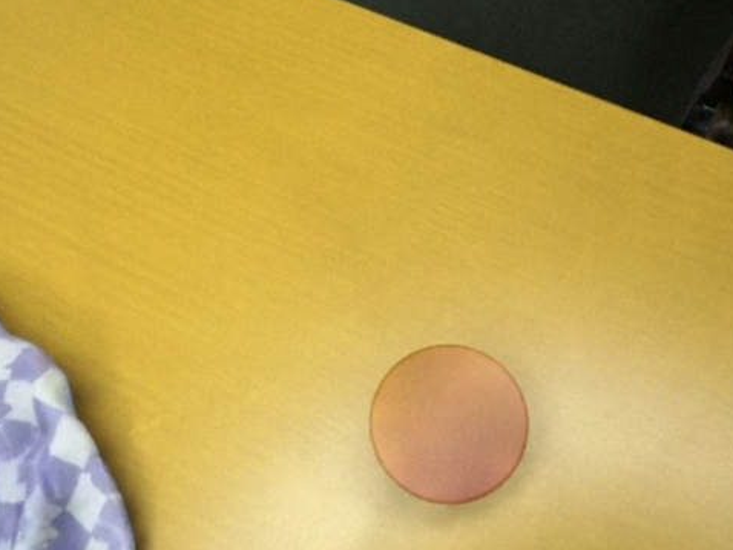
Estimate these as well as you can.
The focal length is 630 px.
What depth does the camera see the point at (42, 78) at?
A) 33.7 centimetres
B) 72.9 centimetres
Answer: A
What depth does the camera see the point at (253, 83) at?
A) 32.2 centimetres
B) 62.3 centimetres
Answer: A
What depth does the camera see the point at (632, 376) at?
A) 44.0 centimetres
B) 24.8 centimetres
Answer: B
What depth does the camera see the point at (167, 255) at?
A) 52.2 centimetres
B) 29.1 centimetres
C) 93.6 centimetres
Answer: B
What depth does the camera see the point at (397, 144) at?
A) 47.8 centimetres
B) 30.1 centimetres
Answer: B
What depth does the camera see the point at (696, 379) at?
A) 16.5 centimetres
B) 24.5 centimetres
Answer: B
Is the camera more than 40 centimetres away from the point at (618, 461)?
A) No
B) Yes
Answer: A
